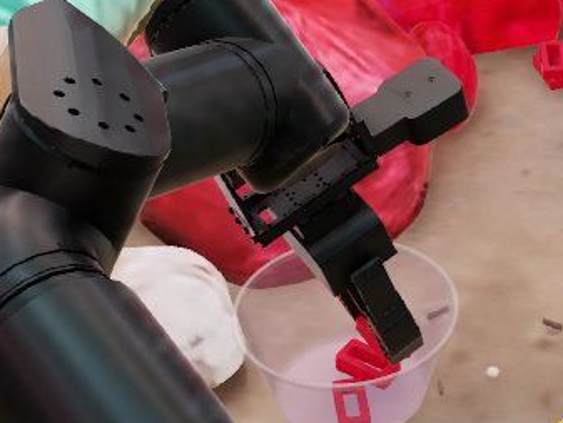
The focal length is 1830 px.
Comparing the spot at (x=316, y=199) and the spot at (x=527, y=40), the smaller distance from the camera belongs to the spot at (x=316, y=199).
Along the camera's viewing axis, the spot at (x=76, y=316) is 0.77 m out.
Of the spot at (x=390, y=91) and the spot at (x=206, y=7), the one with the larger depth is the spot at (x=390, y=91).
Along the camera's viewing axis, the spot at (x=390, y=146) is 1.24 m out.
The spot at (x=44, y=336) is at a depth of 0.77 m.
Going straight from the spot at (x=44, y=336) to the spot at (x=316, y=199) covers 0.48 m.
